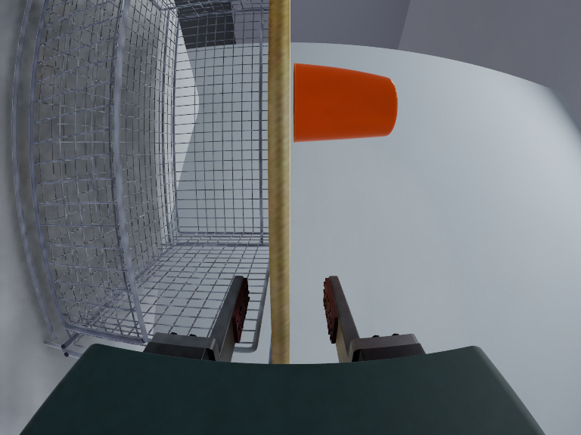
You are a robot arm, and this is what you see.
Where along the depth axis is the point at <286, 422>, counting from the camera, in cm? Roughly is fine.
6 centimeters

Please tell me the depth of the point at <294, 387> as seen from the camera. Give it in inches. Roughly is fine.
3 inches

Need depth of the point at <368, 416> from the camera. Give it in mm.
63 millimeters

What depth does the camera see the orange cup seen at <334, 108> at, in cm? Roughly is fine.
21 centimeters

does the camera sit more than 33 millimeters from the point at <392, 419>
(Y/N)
Y

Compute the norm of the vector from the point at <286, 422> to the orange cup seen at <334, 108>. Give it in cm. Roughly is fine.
20 centimeters

